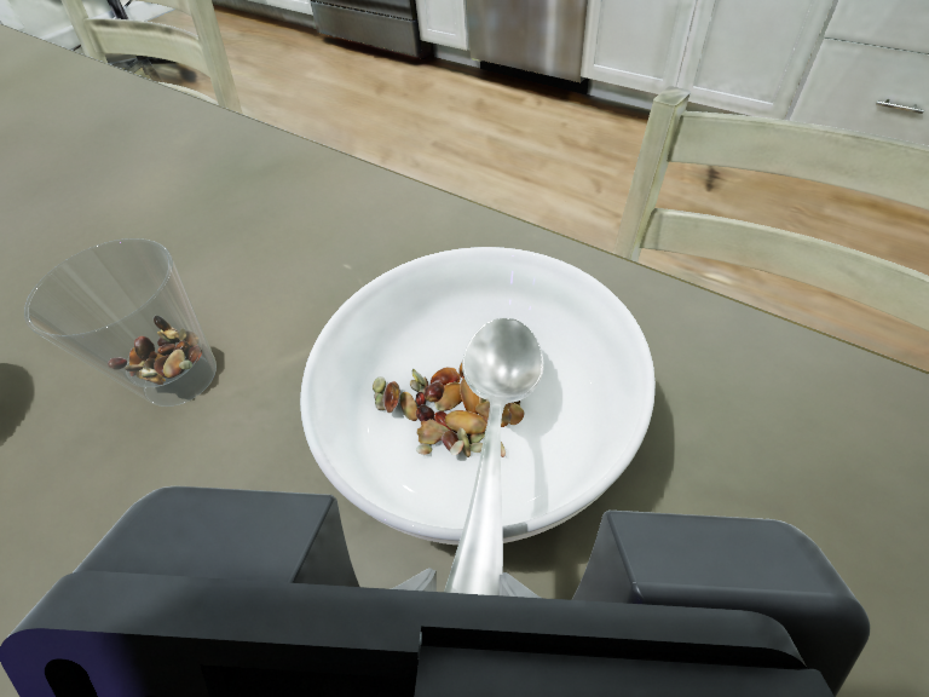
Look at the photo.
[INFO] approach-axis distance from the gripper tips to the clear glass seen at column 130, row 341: 0.13 m
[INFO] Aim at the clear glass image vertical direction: up
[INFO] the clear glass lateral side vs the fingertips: left
